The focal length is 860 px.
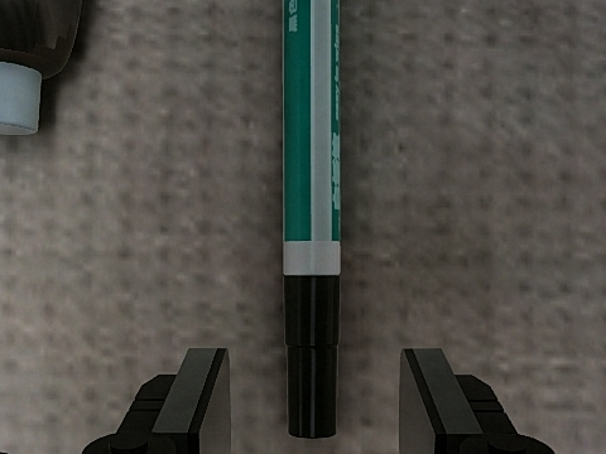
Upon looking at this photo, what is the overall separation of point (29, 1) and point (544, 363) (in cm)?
17.0

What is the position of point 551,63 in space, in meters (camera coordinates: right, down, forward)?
(0.072, -0.047, 0.249)

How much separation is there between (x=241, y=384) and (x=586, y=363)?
9.8cm

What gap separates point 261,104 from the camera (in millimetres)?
248

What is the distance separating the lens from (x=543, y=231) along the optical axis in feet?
0.808

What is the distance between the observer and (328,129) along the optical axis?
9.21 inches

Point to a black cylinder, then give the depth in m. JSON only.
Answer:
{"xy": [317, 304], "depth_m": 0.230}

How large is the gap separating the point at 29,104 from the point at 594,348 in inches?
6.66

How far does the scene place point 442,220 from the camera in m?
0.246

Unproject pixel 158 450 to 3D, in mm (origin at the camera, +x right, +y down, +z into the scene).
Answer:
(-19, 29, 110)

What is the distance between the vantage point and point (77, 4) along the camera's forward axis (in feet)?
0.751

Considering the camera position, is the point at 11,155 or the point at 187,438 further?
the point at 11,155

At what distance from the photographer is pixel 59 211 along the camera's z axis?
247mm

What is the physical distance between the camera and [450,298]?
0.805 ft

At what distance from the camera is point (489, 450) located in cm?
10.9

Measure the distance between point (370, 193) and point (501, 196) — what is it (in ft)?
0.123
